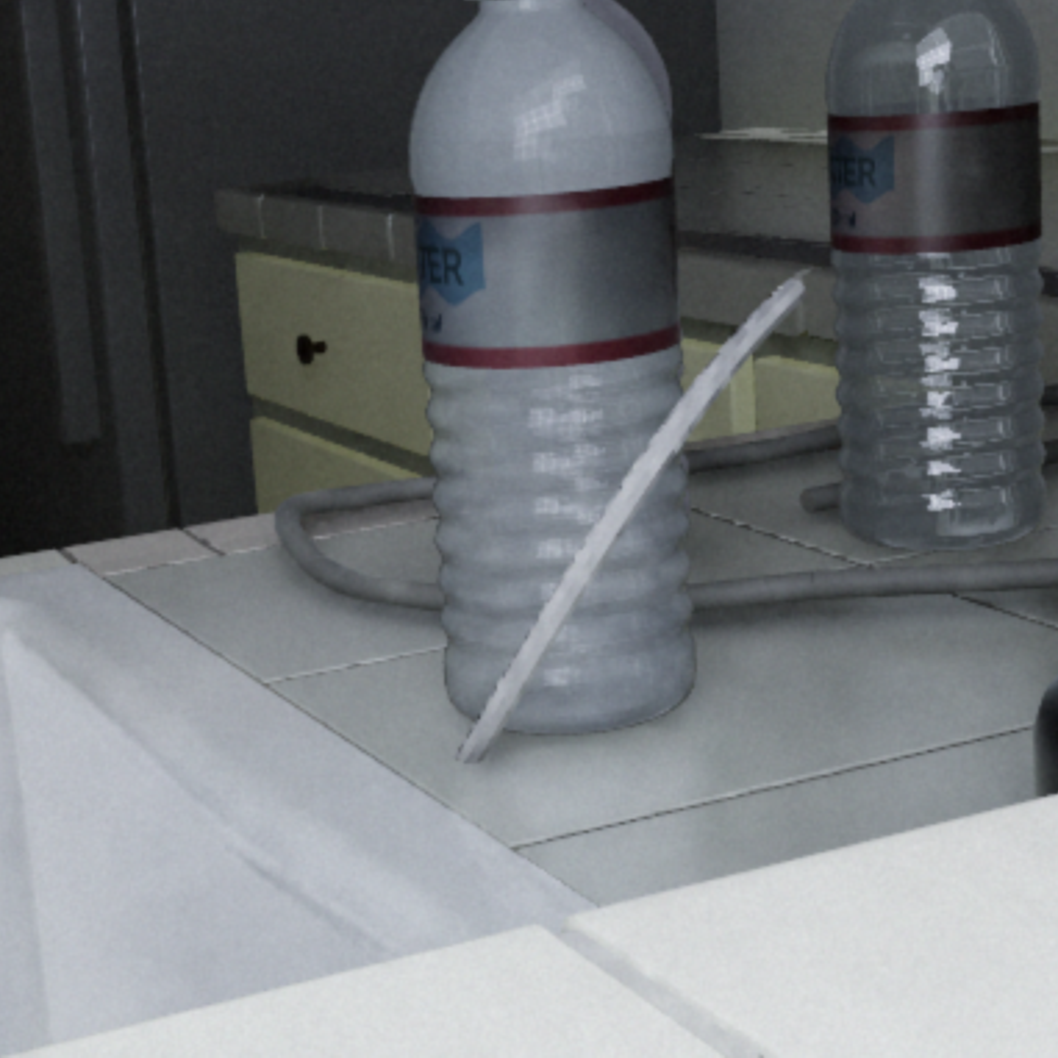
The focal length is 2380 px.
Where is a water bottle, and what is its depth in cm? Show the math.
Position in the image: (970, 159)
Opposite edges: (836, 273), (1038, 269)
Size in pixels = sqrt((1038 - 836)^2 + (273 - 269)^2) = 202 px
Physical size ≈ 6.0 cm
Distance = focal length * physical size / size in pixels = 2380 * 6.0 / 202 = 70.7 cm
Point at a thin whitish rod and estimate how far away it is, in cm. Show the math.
Position in the image: (567, 601)
Opposite edges: (456, 760), (789, 278)
Size in pixels = sqrt((789 - 456)^2 + (760 - 278)^2) = 586 px
Physical size ≈ 14.4 cm
Distance = focal length * physical size / size in pixels = 2380 * 14.4 / 586 = 58.5 cm
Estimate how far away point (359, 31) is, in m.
2.43
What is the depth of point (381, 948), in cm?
49.4
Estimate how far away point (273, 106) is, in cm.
241.0
